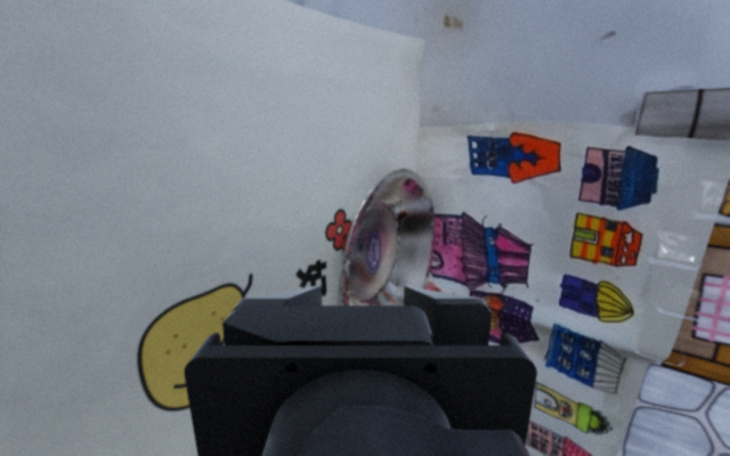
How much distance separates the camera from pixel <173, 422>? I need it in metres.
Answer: 0.176 metres
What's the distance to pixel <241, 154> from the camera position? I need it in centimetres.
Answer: 18.4 centimetres
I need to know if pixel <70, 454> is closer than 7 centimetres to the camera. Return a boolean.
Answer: false
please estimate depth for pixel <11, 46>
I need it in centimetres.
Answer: 11.0 centimetres
